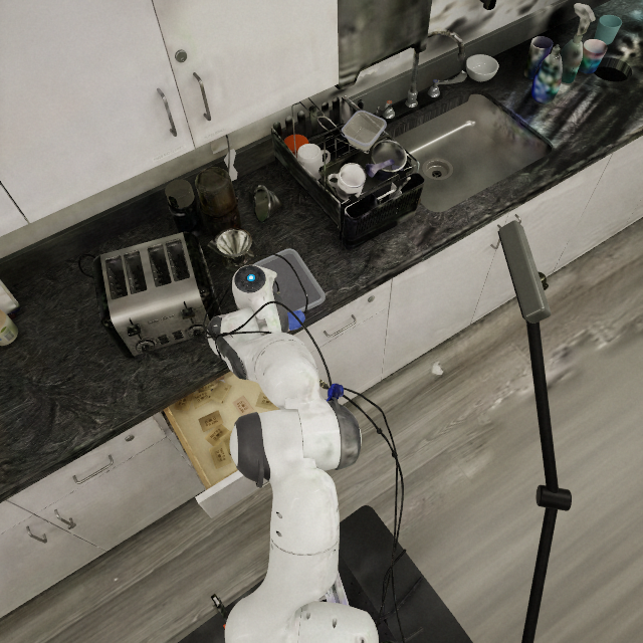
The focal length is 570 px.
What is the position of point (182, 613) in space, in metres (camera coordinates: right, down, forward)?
(-0.491, 1.030, 2.030)

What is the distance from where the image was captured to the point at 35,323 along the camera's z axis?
164.9 cm

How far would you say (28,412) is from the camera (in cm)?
150.3

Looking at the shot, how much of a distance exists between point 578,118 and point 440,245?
2.504 ft

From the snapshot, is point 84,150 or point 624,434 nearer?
point 84,150

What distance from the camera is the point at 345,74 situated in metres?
1.613

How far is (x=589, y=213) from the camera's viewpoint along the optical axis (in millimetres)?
2295

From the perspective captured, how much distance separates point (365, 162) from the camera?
1.748 metres

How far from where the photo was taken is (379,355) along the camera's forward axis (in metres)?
2.137

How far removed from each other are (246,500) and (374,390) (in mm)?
689

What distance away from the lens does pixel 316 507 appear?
2.821 feet

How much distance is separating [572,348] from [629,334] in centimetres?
27.2

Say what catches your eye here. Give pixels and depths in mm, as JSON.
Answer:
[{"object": "clear food tub", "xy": [369, 123], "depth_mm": 1640}, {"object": "cabinet door", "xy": [21, 551], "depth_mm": 1683}, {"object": "toaster", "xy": [148, 307], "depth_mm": 1441}, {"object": "dark brown container", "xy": [221, 192], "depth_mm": 1625}]

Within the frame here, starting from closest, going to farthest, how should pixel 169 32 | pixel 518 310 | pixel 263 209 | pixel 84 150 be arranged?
pixel 169 32 → pixel 84 150 → pixel 263 209 → pixel 518 310

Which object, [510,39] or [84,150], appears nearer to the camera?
[84,150]

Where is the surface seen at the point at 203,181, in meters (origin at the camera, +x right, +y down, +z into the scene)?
(-0.334, -0.397, 1.627)

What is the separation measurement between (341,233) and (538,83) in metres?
0.940

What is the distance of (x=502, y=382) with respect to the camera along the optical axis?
244.3 cm
